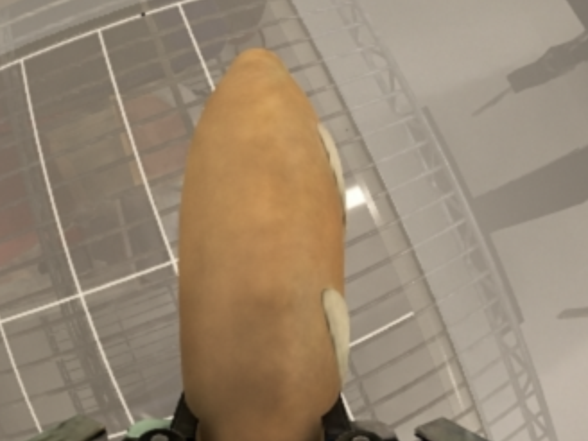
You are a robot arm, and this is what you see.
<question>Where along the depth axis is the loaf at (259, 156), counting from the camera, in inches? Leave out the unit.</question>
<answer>4.5</answer>
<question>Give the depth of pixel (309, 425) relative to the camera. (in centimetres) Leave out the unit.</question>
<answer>11.0</answer>
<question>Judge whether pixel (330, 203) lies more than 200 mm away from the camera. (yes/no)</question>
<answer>no</answer>
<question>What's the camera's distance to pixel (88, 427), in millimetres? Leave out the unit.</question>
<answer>90</answer>
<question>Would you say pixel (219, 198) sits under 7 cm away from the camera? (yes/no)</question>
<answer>no</answer>
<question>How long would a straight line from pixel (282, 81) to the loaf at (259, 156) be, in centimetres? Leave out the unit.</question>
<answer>3.0</answer>
